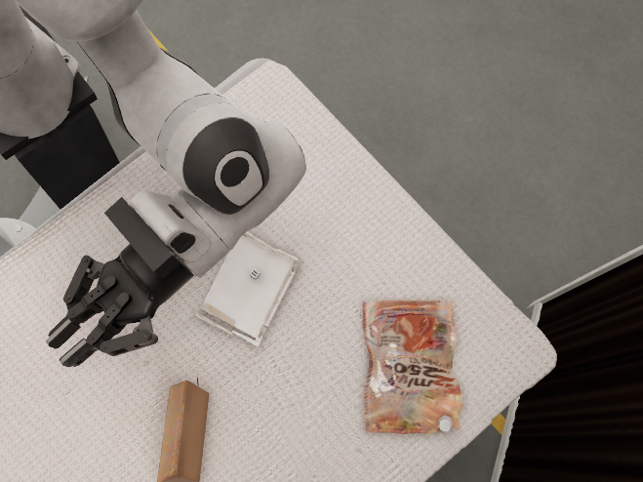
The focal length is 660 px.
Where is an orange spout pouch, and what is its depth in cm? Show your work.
Location: (405, 333)
Edges: (410, 300), (413, 433)
Size in the image = √((413 - 410)² + (433 - 300)²) = 133 px
Real size ≈ 18.2 cm
Depth = focal length · real size / size in the image = 660 · 18.2 / 133 = 90.3 cm
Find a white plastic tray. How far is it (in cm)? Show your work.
Location: (252, 311)
Edges: (226, 332), (271, 247)
Size in the image = √((271 - 226)² + (332 - 247)²) = 96 px
Real size ≈ 14.0 cm
Depth = focal length · real size / size in the image = 660 · 14.0 / 96 = 96.2 cm
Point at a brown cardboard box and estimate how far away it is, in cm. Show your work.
Location: (184, 393)
Edges: (178, 481), (190, 381)
Size in the image = √((190 - 178)² + (481 - 381)²) = 101 px
Real size ≈ 12.6 cm
Depth = focal length · real size / size in the image = 660 · 12.6 / 101 = 82.3 cm
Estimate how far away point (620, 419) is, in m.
1.03
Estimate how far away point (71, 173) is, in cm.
115.2
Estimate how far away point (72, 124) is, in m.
1.03
